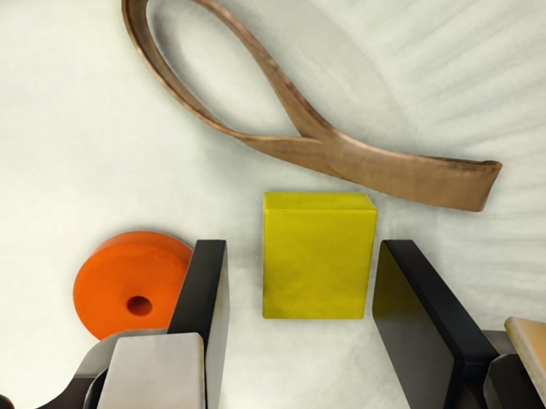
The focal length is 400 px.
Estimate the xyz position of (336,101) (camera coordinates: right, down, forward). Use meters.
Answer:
(0.015, -0.025, 0.096)

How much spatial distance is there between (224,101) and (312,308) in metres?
0.06

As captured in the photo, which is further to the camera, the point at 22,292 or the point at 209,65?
the point at 22,292

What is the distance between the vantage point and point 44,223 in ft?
0.35

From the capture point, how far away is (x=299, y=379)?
13.2cm

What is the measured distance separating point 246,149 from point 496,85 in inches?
2.21

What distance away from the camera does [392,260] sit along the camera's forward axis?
0.272 feet

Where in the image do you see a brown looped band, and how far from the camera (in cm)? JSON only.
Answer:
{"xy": [320, 137], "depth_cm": 8.4}

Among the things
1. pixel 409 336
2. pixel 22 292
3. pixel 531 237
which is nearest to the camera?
pixel 409 336

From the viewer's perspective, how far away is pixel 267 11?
0.08 metres

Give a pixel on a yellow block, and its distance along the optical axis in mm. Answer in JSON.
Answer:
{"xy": [333, 248], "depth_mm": 97}

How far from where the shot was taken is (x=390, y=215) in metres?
0.11

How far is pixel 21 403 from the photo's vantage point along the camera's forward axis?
0.13 metres

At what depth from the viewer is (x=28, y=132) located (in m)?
0.10

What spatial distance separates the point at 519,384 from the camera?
49 mm

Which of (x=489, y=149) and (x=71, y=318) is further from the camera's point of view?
(x=71, y=318)

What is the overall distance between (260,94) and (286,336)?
74 millimetres

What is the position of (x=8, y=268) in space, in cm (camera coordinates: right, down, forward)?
(-7.6, 1.8, 11.2)

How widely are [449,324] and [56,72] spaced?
0.10 meters
